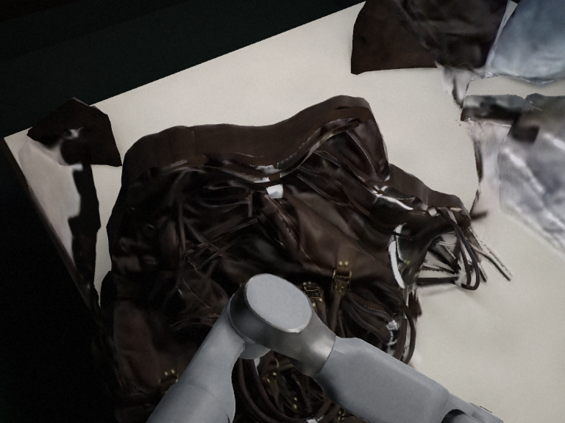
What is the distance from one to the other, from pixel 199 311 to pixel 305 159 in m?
0.38

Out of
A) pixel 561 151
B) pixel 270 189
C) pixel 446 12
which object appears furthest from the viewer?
pixel 446 12

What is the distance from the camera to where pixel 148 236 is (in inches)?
57.17

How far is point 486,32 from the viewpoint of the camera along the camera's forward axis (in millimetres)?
2267

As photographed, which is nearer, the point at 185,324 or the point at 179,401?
the point at 179,401

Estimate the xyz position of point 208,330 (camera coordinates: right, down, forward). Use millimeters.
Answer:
(-153, 245, 1368)

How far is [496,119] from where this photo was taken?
2.07 m

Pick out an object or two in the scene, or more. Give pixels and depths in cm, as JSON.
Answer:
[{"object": "dark brown handbags", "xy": [304, 231], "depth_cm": 135.6}]

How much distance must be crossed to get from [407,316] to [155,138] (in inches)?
27.49

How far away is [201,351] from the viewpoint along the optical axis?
883mm

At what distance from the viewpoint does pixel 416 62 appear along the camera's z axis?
2.28m

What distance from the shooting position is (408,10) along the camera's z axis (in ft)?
7.43

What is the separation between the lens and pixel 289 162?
139.3cm

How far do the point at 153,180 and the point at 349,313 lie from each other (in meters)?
0.51

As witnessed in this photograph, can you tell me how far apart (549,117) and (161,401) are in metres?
1.65

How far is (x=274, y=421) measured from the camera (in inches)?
50.62

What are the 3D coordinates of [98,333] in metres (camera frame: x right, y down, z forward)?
(-0.425, 0.282, 1.533)

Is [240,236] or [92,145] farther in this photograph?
[92,145]
